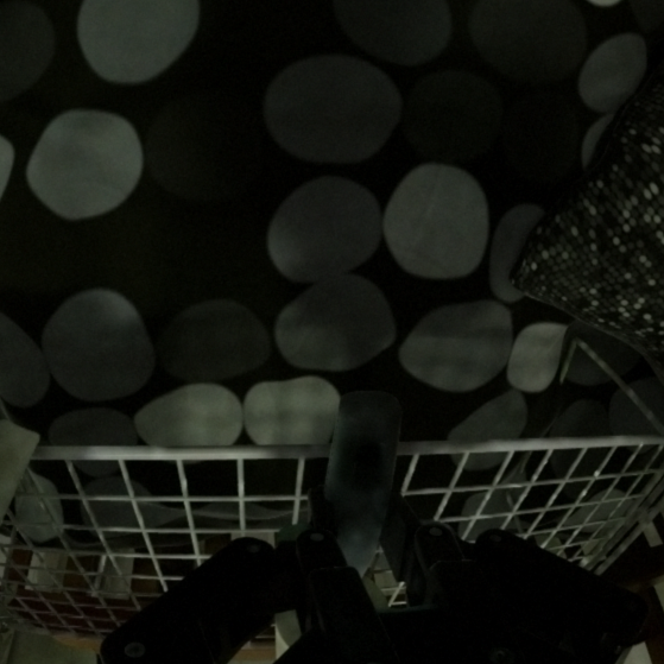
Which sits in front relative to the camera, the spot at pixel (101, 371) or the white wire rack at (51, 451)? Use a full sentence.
Between the spot at pixel (101, 371) and the white wire rack at (51, 451), the lens is nearest to the white wire rack at (51, 451).
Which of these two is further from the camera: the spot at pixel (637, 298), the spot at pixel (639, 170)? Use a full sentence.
Of the spot at pixel (637, 298) and the spot at pixel (639, 170), the one with the larger depth is the spot at pixel (637, 298).
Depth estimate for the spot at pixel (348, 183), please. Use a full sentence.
The z-distance from the camera to the spot at pixel (348, 183) is 277 mm.
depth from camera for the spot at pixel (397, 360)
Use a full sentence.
Measured from the camera, the spot at pixel (397, 360) is 356 mm away.
